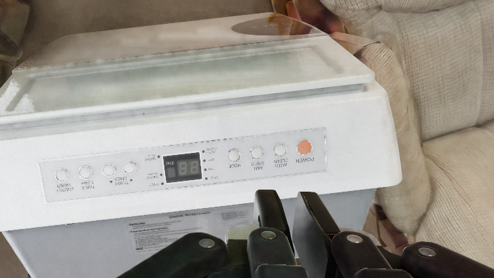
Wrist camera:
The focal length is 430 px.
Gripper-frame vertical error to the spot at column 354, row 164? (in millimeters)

80 down

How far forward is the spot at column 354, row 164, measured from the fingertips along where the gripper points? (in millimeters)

301

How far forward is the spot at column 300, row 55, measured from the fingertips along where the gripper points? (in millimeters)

422

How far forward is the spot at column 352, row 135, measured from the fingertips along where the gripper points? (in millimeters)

307

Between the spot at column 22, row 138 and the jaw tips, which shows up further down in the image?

the jaw tips

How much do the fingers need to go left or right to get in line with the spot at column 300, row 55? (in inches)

3.3 to the right

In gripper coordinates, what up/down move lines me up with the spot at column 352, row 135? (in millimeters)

49 down

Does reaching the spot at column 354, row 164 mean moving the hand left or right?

right

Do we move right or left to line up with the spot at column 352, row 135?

right

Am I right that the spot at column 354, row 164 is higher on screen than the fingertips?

yes

